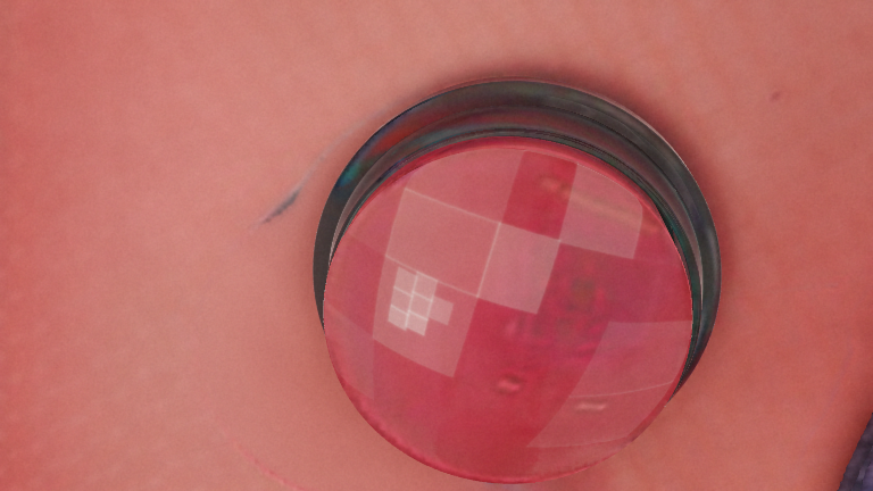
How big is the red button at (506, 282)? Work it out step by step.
Real span ≈ 8.2 cm
Opposite edges: (367, 422), (657, 132)
Span in the image = √((657 - 367)² + (422 - 132)²) = 410 px
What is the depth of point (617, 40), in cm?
17.6
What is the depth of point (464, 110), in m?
0.172
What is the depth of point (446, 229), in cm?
15.6
